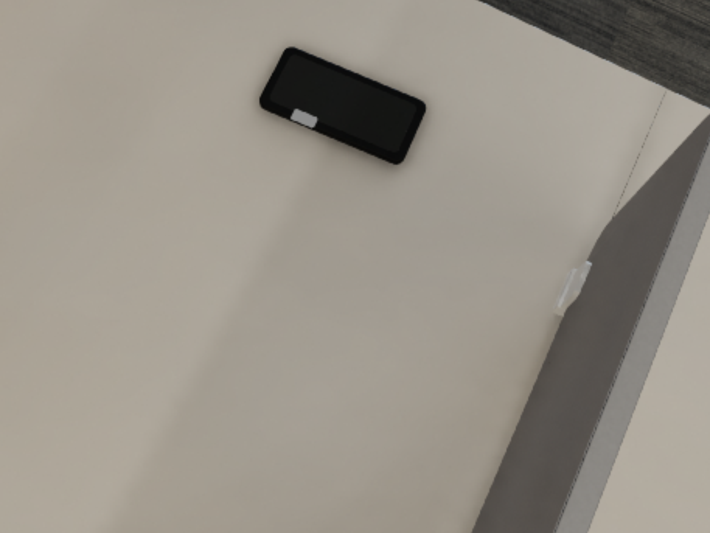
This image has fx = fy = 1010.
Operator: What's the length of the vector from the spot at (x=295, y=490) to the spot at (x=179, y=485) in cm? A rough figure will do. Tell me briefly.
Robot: Approximately 10 centimeters.
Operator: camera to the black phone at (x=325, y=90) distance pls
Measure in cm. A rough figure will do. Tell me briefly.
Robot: Approximately 97 centimeters.
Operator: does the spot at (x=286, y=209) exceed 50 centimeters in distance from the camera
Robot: Yes.
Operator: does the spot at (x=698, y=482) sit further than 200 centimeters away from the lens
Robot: No.
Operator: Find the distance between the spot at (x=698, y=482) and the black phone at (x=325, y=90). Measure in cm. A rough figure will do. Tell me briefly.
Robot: Just about 50 centimeters.
